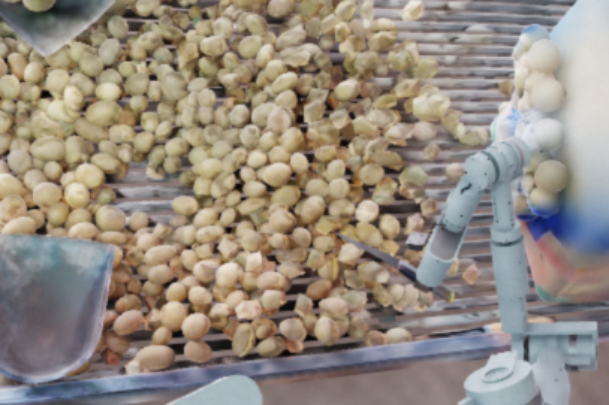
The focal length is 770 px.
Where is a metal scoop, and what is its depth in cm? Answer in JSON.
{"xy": [66, 298], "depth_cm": 126.9}
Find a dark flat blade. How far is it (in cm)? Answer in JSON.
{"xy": [398, 265], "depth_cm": 138.2}
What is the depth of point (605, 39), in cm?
132.0
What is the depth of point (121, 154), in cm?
141.9
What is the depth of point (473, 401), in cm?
90.6
